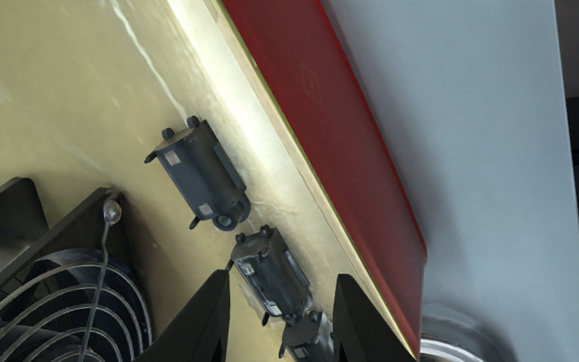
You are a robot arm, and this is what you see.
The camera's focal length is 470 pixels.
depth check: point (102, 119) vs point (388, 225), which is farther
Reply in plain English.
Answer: I'd go with point (388, 225).
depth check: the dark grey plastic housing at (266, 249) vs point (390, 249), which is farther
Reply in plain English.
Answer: I'd go with point (390, 249).
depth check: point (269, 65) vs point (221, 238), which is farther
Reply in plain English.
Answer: I'd go with point (221, 238).
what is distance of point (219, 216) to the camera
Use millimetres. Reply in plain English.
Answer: It's about 146mm away.
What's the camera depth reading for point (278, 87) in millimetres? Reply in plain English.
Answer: Looks like 133mm.
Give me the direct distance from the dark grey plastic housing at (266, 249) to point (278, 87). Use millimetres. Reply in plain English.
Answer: Straight line: 50mm.
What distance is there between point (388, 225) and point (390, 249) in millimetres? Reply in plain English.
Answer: 10mm
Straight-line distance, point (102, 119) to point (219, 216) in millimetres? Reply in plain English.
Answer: Close to 49mm.
